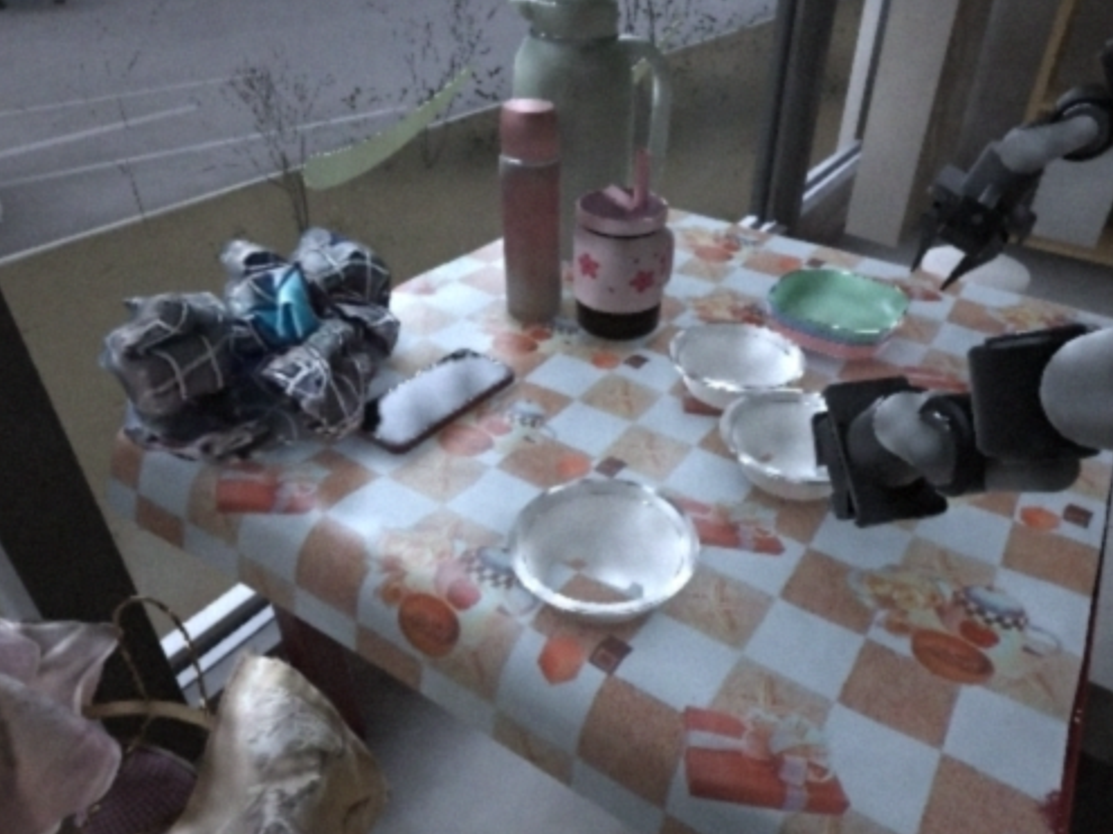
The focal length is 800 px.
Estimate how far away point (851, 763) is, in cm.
47.9
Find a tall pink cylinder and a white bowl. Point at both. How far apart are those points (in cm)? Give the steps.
Tall pink cylinder: pixel (543, 232), depth ≈ 85.8 cm
White bowl: pixel (648, 529), depth ≈ 61.6 cm
Offset across the image ≈ 30.3 cm
Depth offset = 85.8 − 61.6 = 24.2 cm
Straight-line distance = √(offset across the image² + depth offset²) = √(30.3² + 24.2²) = 38.8 cm
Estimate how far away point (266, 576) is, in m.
0.650
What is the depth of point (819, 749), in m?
0.486
